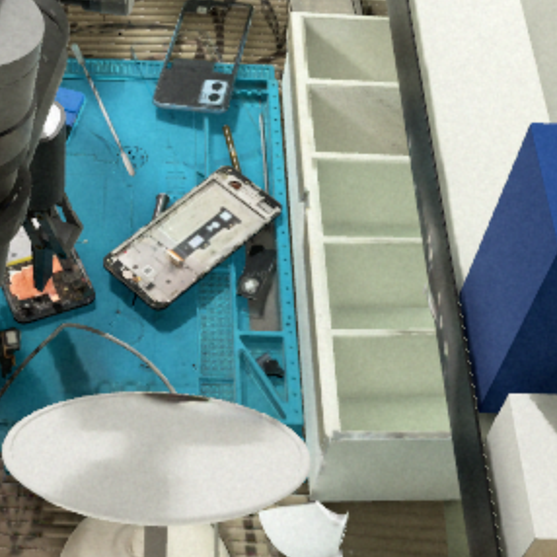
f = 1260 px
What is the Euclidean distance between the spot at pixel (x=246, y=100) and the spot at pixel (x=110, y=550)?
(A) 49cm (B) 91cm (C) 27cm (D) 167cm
(A) 49cm
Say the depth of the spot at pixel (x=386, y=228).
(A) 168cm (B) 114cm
(B) 114cm
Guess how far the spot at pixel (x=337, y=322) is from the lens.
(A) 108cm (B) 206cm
(A) 108cm
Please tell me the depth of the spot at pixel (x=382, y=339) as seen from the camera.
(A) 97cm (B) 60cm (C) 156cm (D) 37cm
(A) 97cm
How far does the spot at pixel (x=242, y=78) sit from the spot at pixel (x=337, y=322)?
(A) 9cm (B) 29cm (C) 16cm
(B) 29cm
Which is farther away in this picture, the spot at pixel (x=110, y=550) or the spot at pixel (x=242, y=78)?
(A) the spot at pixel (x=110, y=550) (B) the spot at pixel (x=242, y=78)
(B) the spot at pixel (x=242, y=78)
